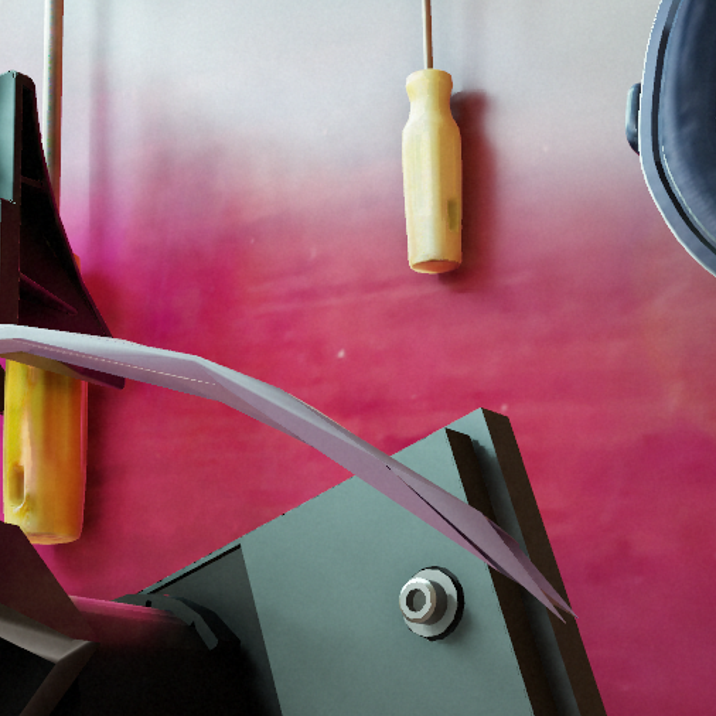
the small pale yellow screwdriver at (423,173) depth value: 577 millimetres
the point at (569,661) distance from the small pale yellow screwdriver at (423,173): 232 millimetres
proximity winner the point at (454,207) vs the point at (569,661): The point at (569,661)
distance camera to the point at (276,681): 414 millimetres
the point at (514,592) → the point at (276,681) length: 64 millimetres
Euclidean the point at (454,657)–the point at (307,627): 42 millimetres
